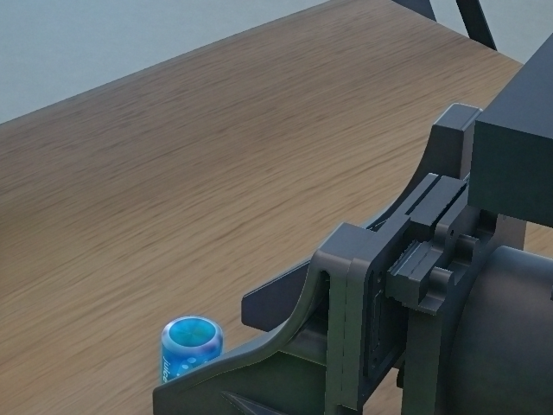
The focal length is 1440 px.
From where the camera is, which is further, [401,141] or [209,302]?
[401,141]

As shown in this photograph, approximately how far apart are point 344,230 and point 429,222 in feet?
0.083

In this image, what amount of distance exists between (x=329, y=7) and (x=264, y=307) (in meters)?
0.327

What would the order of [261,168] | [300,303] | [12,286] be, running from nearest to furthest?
[300,303] → [12,286] → [261,168]

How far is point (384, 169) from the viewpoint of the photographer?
0.679 m

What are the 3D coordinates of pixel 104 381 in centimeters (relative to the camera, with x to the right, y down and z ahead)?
(-6.4, 6.5, 53.8)

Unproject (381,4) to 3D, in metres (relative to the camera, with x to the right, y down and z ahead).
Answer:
(0.060, -0.116, 0.827)

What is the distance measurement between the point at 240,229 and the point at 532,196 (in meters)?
0.274

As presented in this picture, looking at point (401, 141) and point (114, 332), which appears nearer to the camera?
point (114, 332)

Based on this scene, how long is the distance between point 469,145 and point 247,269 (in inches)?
6.26

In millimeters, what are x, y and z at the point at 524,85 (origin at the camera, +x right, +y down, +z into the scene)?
(65, -32, 381)

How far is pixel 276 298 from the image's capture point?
1.723 ft

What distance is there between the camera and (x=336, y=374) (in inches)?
16.22

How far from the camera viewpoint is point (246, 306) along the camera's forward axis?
53.4 centimetres

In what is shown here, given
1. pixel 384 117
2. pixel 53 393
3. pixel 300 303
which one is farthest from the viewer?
pixel 384 117

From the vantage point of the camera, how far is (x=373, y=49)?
0.780 meters

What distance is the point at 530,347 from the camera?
41.6cm

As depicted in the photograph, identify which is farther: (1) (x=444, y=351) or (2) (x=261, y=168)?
(2) (x=261, y=168)

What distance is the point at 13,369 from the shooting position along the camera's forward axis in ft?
1.767

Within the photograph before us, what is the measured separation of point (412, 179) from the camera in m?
0.478

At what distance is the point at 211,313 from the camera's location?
0.577 metres

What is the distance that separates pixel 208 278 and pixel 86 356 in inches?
2.77

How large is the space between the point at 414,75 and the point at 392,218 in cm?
35.7
